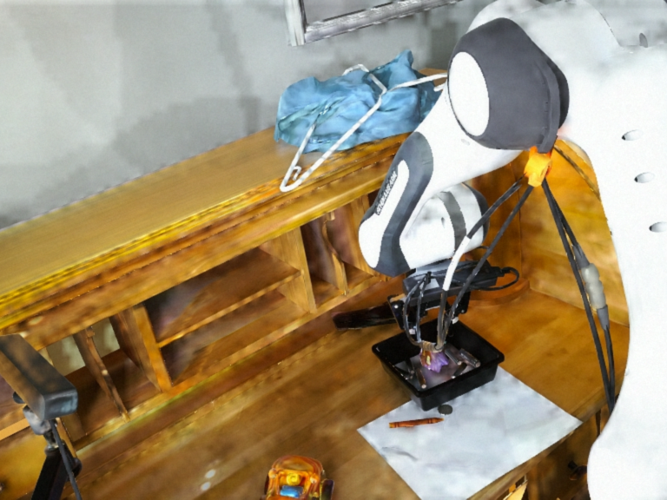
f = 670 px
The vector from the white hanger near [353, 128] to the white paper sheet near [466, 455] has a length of 52 cm.
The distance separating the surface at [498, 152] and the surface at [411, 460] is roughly 53 cm.
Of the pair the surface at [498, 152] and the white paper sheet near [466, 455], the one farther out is the white paper sheet near [466, 455].
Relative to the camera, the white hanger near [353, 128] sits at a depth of 100 cm.
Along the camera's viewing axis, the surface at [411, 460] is 102 cm out.
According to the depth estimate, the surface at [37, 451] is 86 cm from the camera.
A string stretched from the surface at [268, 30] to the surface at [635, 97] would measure 87 cm.
